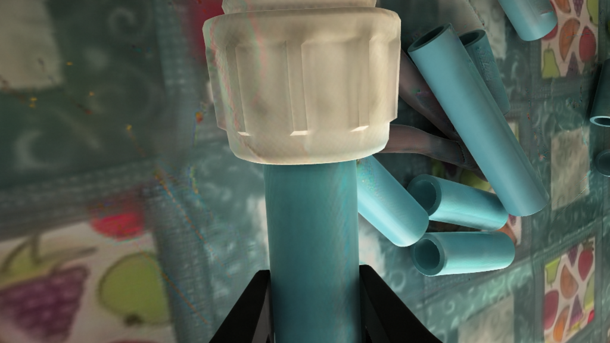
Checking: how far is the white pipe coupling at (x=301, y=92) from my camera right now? ~7.6 cm
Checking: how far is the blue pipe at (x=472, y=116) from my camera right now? ~19.4 cm
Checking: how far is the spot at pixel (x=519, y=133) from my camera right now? ~27.1 cm
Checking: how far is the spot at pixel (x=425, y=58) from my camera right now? ~18.6 cm
